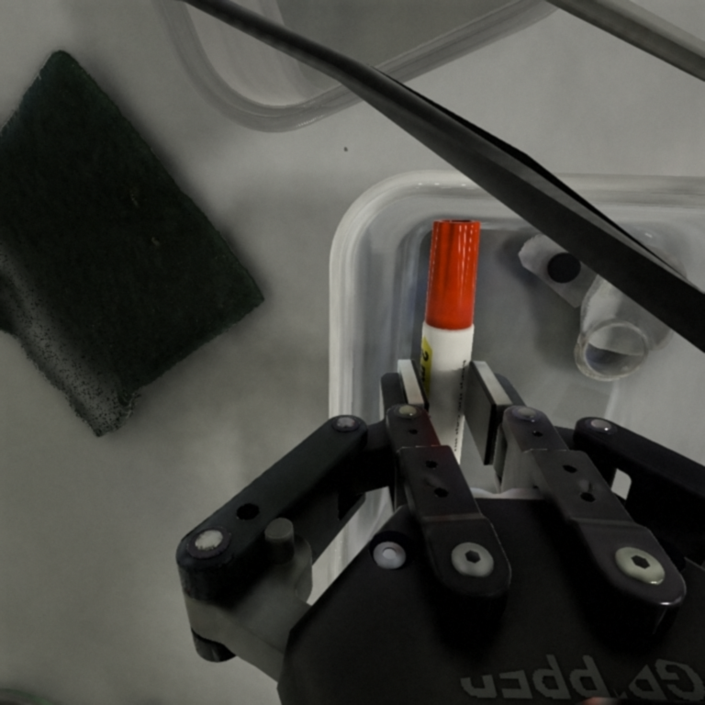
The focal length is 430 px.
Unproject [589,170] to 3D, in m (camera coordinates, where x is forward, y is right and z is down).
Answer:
(0.138, 0.077, -0.059)

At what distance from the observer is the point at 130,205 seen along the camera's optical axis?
0.570ft

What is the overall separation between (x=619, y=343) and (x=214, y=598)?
0.145 metres

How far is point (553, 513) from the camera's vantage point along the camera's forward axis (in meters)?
0.084

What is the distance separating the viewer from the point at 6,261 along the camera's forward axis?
0.193m

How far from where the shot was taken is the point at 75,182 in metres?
0.175

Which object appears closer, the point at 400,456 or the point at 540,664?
the point at 540,664

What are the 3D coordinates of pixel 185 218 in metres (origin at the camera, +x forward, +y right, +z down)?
(0.174, -0.068, -0.054)

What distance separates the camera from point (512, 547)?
7.9cm

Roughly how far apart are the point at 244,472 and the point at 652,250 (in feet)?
0.668

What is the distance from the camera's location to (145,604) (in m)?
0.303

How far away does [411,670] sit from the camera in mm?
60

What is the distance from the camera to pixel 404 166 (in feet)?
0.500

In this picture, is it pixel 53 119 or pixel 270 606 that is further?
pixel 53 119

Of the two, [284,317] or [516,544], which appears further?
[284,317]

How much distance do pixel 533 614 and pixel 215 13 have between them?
0.083 metres

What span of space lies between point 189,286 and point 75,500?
7.66 inches

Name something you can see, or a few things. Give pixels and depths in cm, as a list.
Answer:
- black stopper [565,262]: 14.0 cm
